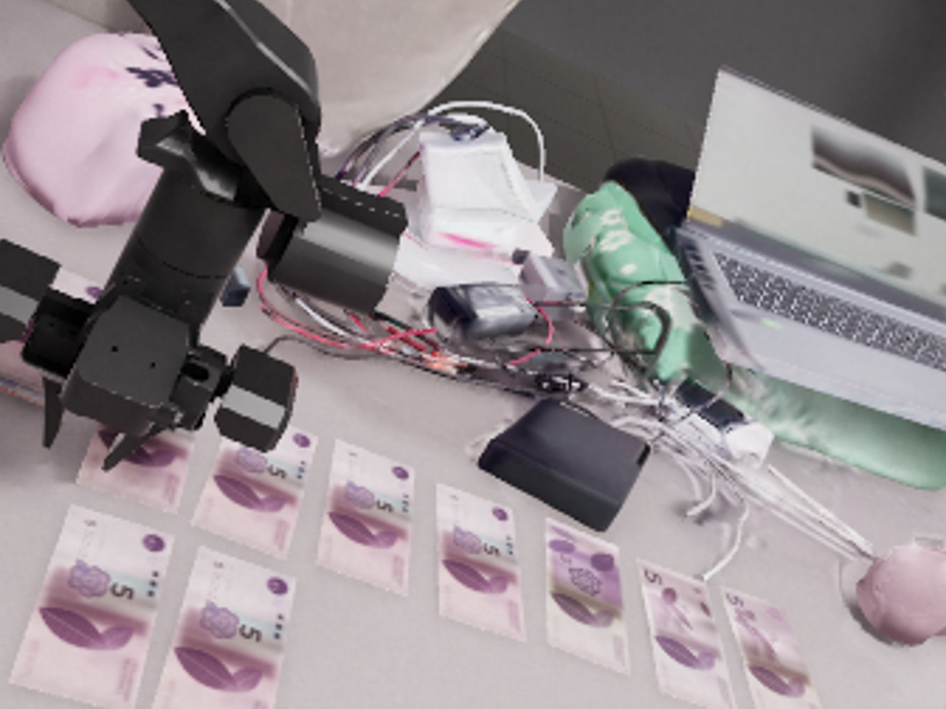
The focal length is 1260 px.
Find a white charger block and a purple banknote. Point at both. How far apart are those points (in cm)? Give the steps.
White charger block: pixel (449, 178), depth ≈ 123.6 cm
Purple banknote: pixel (114, 589), depth ≈ 70.4 cm
Offset in the image plane ≈ 29.4 cm
Depth offset = 123.6 - 70.4 = 53.2 cm
Total distance = √(offset in the image plane² + depth offset²) = √(29.4² + 53.2²) = 60.8 cm
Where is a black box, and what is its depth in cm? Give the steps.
Location: (581, 460)
Opposite edges: (510, 427), (630, 491)
Size in the image = √((630 - 510)² + (491 - 427)²) = 136 px
Actual size ≈ 10.7 cm
Distance from the camera = focal length · actual size / size in the image = 1260 · 10.7 / 136 = 99.1 cm
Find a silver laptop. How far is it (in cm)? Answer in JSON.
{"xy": [834, 243], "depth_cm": 143.9}
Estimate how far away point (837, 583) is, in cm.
109.2
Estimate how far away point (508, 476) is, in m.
0.978
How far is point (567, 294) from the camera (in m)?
1.242
